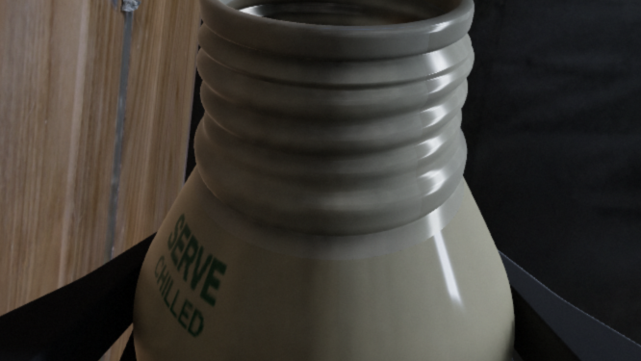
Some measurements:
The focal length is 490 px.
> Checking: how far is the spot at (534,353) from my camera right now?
0.076 metres
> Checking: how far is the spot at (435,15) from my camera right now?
0.070 metres
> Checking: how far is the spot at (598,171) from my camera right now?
0.737 metres
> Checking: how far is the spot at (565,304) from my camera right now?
0.080 metres
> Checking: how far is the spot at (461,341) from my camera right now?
0.065 metres
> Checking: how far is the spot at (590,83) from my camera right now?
0.721 metres
